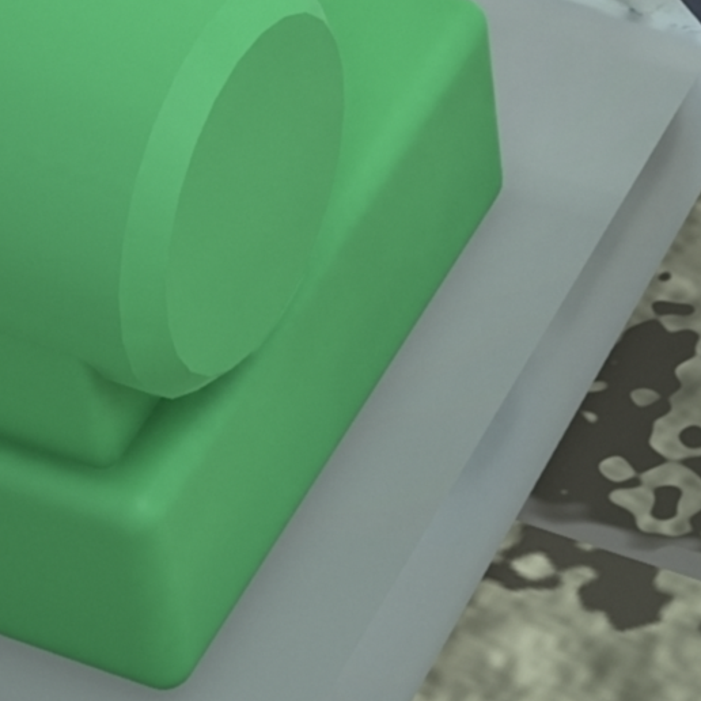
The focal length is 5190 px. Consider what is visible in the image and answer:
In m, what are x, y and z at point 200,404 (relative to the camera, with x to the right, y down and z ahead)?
(-0.036, 0.013, 1.244)

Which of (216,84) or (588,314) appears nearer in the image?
(216,84)

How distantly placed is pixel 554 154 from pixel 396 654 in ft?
0.542

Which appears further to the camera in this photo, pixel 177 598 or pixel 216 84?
pixel 177 598

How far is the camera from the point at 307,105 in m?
1.223

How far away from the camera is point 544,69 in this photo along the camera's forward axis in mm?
1410

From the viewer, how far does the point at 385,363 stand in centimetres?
133.2

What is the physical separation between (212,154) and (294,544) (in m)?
0.158

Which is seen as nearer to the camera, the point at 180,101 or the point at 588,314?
the point at 180,101

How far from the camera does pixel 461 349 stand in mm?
1345

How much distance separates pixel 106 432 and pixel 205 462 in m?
0.031

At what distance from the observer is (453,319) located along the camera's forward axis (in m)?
1.352

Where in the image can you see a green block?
[290, 322]

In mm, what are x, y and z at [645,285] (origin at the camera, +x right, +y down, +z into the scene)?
(80, -17, 1396)

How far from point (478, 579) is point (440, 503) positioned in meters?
0.031

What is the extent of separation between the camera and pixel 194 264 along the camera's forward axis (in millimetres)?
1190

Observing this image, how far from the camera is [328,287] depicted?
4.204 ft

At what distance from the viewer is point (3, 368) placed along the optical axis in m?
1.220
